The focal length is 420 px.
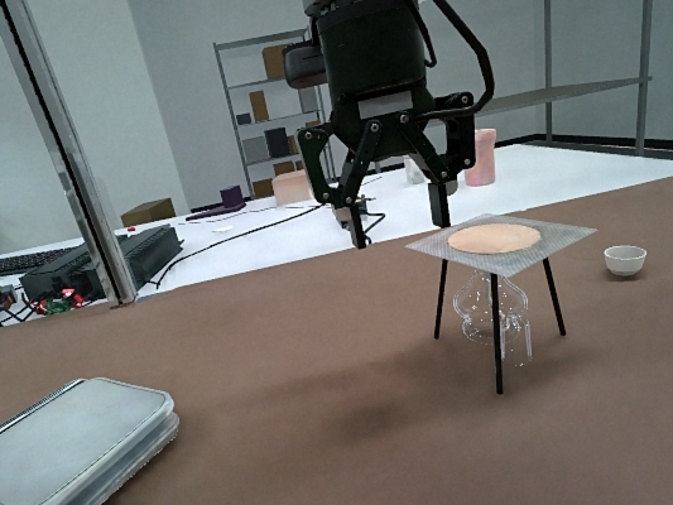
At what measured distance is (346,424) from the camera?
382 mm

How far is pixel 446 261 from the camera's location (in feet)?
1.456

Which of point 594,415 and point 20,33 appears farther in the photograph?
point 20,33

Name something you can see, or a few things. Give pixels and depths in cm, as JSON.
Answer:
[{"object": "digital balance", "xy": [90, 441], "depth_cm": 35.6}, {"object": "relay board", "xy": [66, 302], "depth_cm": 79.8}, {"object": "wire gauze", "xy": [491, 240], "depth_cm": 41.3}, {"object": "crucible", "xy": [623, 256], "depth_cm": 56.7}, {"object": "black tripod stand", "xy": [495, 277], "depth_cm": 37.8}]

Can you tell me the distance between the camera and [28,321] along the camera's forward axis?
76.4 cm

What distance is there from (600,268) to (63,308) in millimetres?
894

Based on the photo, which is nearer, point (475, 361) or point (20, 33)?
point (475, 361)

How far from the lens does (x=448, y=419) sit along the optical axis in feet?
1.208

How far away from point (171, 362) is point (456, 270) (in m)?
0.425

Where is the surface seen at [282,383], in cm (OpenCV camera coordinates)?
(-5.9, 14.1, 45.6)

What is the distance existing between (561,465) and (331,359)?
0.795 ft

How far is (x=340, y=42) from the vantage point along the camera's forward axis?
29.3 centimetres

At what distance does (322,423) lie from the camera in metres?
0.388

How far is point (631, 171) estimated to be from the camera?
100.4 centimetres

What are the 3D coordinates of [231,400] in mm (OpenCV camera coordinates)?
(-111, 156, 442)

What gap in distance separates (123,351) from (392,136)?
0.487 meters

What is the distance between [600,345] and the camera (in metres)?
0.429

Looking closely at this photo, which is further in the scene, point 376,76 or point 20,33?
point 20,33
